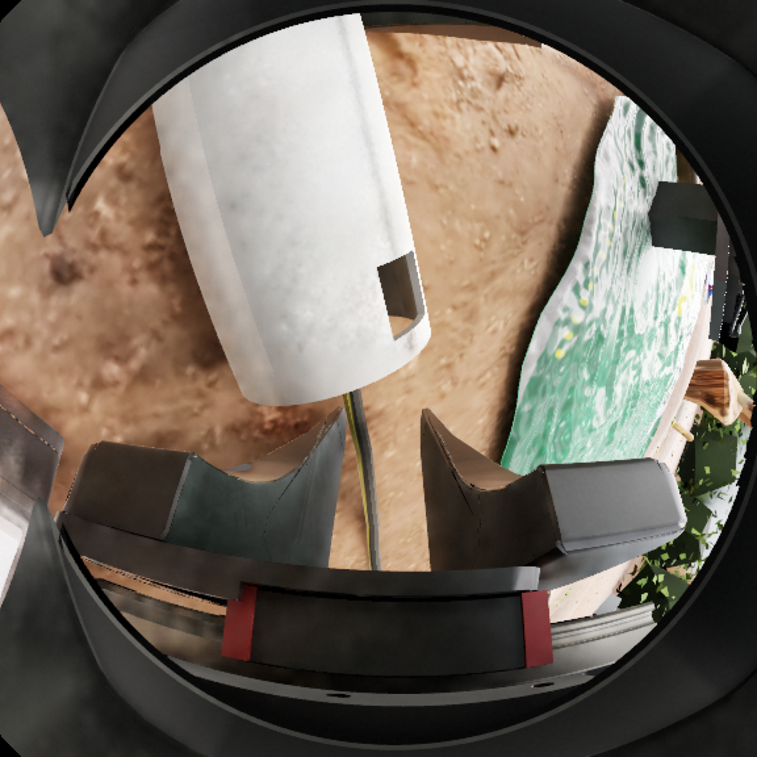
The sideways correction needed to align the end effector with point (609, 216) is 16.1cm right.
With respect to the fingers, point (412, 30) is located on the right.
The forward offset of point (609, 216) from the gripper's fingertips along the approach axis is 15.3cm.
Laterally, point (573, 383) lies away from the gripper tips by 14.1cm right.
Measured from the camera, point (573, 383) is 26.4cm away.
The along-axis distance from the fingertips to point (412, 30) works out to 6.0cm.
